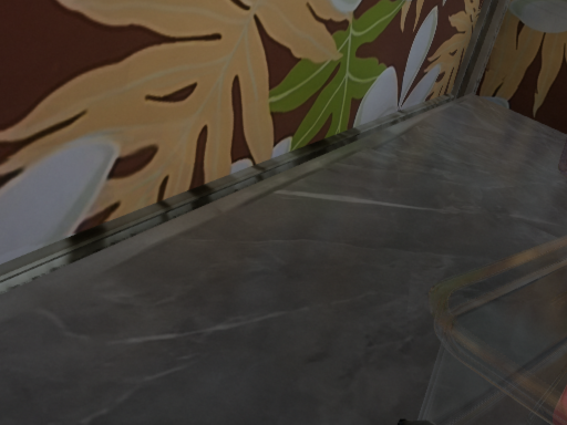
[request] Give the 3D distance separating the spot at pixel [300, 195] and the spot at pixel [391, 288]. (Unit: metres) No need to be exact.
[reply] Roughly 0.08 m
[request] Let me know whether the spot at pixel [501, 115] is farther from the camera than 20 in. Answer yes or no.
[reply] Yes
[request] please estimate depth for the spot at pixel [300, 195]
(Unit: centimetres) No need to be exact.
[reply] Roughly 31 cm
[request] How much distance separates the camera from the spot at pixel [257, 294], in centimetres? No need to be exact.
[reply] Roughly 22 cm
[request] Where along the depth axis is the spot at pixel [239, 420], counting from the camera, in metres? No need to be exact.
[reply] Roughly 0.17 m
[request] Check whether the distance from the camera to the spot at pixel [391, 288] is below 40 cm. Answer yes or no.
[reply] Yes
